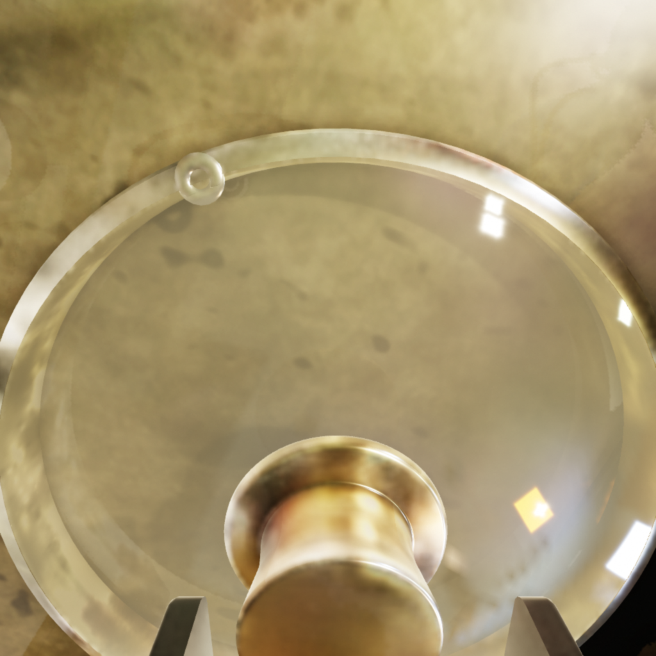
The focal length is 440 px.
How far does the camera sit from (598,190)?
0.381ft

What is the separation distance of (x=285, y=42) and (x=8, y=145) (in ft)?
0.239

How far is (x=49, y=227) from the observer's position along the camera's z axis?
0.377 ft

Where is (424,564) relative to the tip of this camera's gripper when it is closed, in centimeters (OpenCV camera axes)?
(1.8, 0.0, 1.7)

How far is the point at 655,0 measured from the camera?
10.3cm

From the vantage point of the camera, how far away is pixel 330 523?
0.090m

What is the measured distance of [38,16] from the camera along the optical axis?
3.96 inches

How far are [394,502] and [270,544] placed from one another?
3.0 cm

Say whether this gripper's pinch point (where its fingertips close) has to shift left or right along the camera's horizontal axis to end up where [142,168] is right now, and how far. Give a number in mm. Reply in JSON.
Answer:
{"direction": "left", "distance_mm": 53}

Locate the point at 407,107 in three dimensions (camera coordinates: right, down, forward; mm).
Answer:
(20, -55, 109)

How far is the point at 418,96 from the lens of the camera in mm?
108

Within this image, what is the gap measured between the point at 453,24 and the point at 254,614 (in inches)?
5.28

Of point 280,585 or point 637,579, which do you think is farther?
point 637,579

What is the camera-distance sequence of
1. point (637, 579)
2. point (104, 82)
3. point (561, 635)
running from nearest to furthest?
point (561, 635) < point (104, 82) < point (637, 579)

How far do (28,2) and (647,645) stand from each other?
0.903 ft

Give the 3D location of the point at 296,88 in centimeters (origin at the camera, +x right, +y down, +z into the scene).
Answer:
(-0.8, -5.8, 10.7)

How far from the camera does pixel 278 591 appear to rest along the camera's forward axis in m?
0.080

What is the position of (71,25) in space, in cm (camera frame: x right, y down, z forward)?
(-5.9, -7.0, 10.1)

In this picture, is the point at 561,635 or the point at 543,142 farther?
the point at 543,142

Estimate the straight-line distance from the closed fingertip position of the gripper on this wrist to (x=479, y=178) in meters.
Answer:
0.096

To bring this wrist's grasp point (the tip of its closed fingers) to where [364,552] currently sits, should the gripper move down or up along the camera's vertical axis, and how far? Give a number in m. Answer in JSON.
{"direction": "up", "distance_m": 0.018}

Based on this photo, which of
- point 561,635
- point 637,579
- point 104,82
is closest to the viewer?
point 561,635

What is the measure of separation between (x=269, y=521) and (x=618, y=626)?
147 mm

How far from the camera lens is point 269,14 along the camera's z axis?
10.2 cm

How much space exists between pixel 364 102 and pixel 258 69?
0.087ft

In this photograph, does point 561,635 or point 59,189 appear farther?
point 59,189

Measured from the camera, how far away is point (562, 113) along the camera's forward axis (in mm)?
110
